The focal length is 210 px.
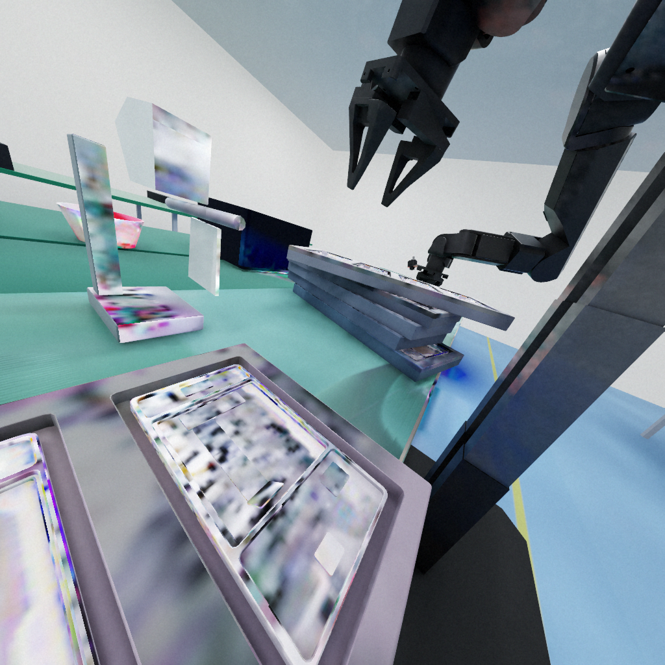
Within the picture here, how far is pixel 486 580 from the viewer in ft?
1.76

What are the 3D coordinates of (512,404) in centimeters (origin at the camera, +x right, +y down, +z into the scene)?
(30.3, 12.1, 35.4)

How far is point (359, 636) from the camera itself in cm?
7.3

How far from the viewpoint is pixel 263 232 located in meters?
0.73

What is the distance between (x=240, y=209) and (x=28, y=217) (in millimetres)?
564

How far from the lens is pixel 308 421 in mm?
160

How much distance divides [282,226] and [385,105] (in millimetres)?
659

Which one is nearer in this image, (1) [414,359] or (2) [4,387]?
(2) [4,387]

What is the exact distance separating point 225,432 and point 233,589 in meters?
0.07

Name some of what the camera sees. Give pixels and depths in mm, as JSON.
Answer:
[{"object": "tray", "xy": [401, 324], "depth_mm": 380}]

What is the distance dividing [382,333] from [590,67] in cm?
61.2

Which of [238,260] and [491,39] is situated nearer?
[491,39]

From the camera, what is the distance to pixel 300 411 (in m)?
0.16

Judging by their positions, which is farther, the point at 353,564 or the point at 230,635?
the point at 353,564

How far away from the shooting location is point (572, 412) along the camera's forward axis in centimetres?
31.5

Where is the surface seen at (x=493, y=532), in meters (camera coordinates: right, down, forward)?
(0.496, 0.616, 0.649)

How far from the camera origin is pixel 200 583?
0.242ft

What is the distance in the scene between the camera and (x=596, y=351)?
0.952ft
